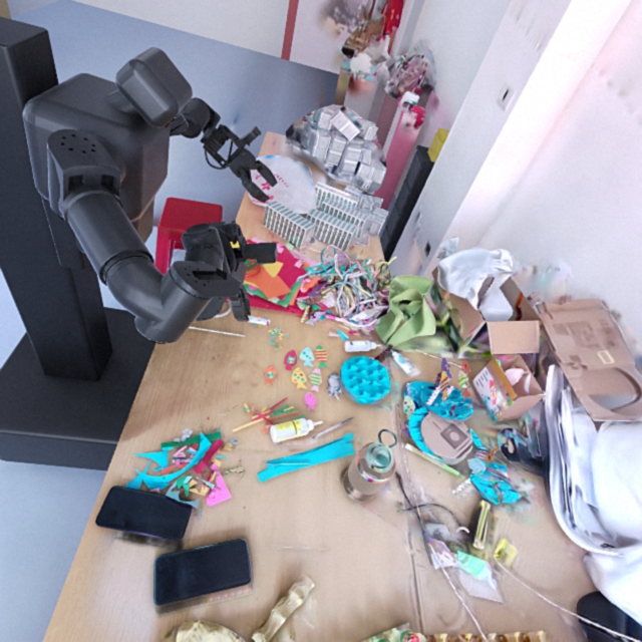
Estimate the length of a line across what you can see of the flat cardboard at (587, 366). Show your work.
Real span ≈ 19.2 cm
Endpoints: (565, 376), (629, 349)
Apparent span = √((629 - 565)² + (376 - 349)²) = 69 px
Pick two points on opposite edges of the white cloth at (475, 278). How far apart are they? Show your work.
Real span ≈ 20.2 cm
Endpoints: (438, 276), (504, 281)
Apparent span = √((504 - 438)² + (281 - 276)²) = 66 px
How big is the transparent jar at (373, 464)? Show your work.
Real span ≈ 16.4 cm
Endpoints: (347, 494), (397, 438)
Apparent span = √((397 - 347)² + (494 - 438)²) = 75 px
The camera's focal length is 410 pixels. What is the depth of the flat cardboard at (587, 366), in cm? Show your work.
Depth = focal length × real span / apparent span = 410 × 19.2 / 69 = 114.1 cm
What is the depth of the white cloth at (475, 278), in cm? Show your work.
Depth = focal length × real span / apparent span = 410 × 20.2 / 66 = 125.5 cm
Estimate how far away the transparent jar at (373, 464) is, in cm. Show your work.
Depth = focal length × real span / apparent span = 410 × 16.4 / 75 = 89.7 cm
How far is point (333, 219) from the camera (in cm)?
153.5
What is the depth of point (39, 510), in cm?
137.9
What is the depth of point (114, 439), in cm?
129.2
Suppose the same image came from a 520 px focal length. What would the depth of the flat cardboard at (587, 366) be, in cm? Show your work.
Depth = focal length × real span / apparent span = 520 × 19.2 / 69 = 144.7 cm
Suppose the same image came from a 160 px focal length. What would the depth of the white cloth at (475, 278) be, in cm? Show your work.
Depth = focal length × real span / apparent span = 160 × 20.2 / 66 = 49.0 cm
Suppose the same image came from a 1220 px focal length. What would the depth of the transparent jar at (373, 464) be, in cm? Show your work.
Depth = focal length × real span / apparent span = 1220 × 16.4 / 75 = 266.8 cm
